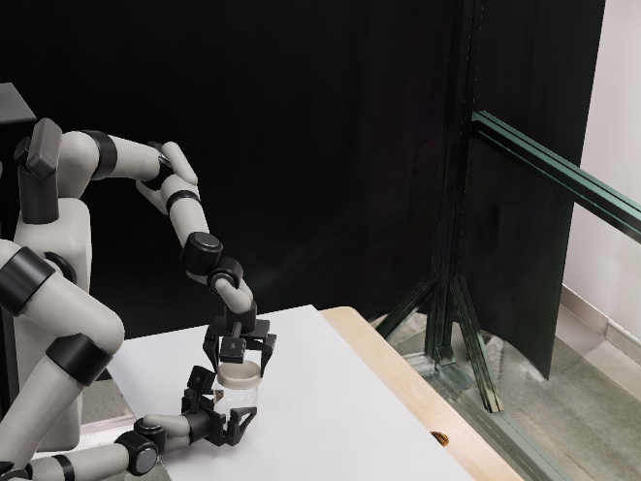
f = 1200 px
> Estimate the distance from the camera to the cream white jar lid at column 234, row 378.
2.19 meters
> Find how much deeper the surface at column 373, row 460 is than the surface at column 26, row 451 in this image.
0.37 meters
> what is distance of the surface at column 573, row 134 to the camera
3.41 meters
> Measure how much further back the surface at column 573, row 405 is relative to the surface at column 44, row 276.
1.77 meters
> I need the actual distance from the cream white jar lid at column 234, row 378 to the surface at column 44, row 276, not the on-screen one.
0.48 meters
